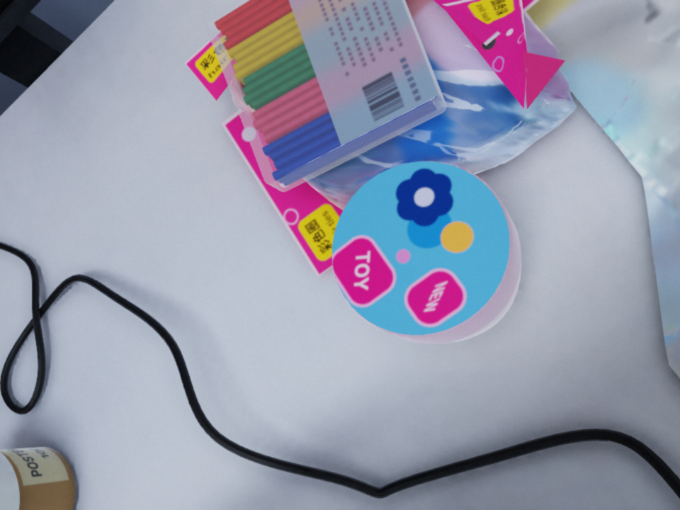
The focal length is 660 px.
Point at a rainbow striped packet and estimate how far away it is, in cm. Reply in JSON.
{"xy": [297, 123], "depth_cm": 27.1}
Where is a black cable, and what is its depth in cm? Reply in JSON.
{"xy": [423, 477], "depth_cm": 27.7}
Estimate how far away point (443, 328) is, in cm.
22.8
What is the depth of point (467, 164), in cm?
28.1
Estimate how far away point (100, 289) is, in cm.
36.6
